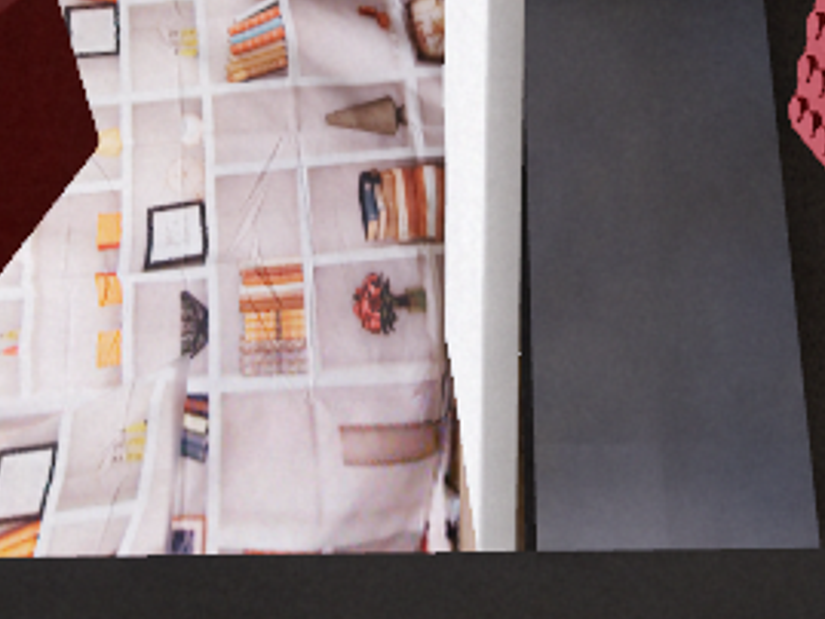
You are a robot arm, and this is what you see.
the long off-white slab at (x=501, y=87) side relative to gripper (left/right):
Right
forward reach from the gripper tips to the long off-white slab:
0.303 m
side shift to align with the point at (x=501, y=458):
0.036 m to the right
